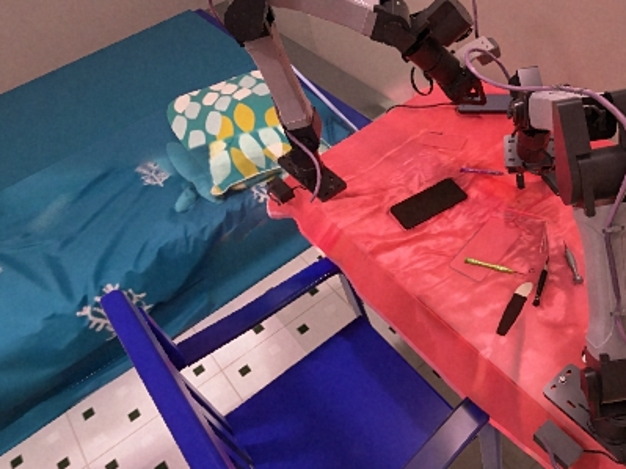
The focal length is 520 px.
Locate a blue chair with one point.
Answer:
(363,457)

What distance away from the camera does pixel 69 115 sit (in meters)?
2.290

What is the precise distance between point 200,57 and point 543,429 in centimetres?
211.8

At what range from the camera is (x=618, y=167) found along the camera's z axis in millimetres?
552

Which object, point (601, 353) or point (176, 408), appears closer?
point (601, 353)

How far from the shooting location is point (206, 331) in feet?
3.615

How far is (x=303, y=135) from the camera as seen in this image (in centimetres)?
110.3

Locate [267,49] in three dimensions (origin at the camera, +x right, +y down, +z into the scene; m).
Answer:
(-0.070, -0.325, 0.980)

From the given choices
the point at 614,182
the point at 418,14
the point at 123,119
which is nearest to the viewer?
the point at 614,182

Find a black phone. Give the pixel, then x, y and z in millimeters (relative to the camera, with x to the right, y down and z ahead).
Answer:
(422,212), at (238, -45, 1091)

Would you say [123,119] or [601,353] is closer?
[601,353]

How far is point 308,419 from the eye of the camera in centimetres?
112.7

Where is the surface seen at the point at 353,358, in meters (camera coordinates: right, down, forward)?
(0.100, 0.289, 1.196)

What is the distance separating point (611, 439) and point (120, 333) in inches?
29.58

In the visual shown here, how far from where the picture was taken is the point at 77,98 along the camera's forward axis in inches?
93.43

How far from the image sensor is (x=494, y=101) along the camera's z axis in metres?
1.273

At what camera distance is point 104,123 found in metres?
2.189

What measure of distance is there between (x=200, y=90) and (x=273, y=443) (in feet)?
4.862

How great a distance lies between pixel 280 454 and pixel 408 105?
895 mm
